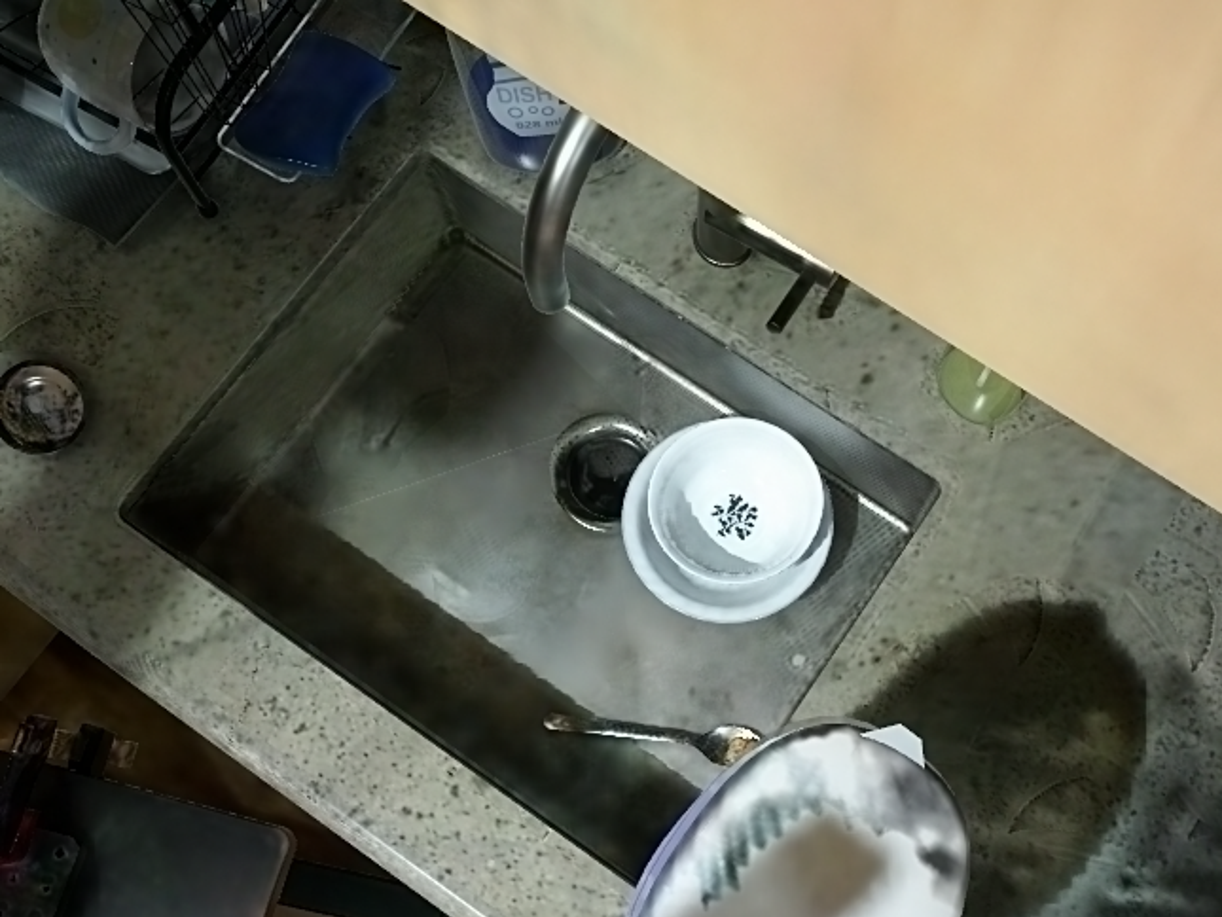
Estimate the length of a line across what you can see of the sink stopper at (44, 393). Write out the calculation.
Real size ≈ 7.8 cm
Edge pixels: (44, 359), (44, 454)
Size in pixels = 454 - 359 = 95 px
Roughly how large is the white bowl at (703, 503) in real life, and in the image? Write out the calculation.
Real size ≈ 14.9 cm
Edge pixels: (674, 562), (797, 439)
Size in pixels = √((797 - 674)² + (562 - 439)²) = 174 px
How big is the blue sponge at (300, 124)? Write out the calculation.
Real size ≈ 11.6 cm
Edge pixels: (272, 167), (354, 45)
Size in pixels = √((354 - 272)² + (167 - 45)²) = 147 px
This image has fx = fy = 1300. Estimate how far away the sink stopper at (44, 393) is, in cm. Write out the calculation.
Distance = focal length · real size / size in pixels = 1300 · 7.8 / 95 = 106.7 cm
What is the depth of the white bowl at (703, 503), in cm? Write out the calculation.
Distance = focal length · real size / size in pixels = 1300 · 14.9 / 174 = 111.3 cm
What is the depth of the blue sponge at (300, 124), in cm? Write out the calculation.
Distance = focal length · real size / size in pixels = 1300 · 11.6 / 147 = 102.6 cm
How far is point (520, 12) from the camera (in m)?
0.398
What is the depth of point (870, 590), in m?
1.145
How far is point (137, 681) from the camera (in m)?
0.972
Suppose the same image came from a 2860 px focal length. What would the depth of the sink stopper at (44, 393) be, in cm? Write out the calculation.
Distance = focal length · real size / size in pixels = 2860 · 7.8 / 95 = 234.8 cm
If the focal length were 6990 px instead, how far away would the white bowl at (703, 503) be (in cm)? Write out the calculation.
Distance = focal length · real size / size in pixels = 6990 · 14.9 / 174 = 598.6 cm
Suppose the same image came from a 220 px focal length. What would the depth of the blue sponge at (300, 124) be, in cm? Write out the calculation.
Distance = focal length · real size / size in pixels = 220 · 11.6 / 147 = 17.4 cm
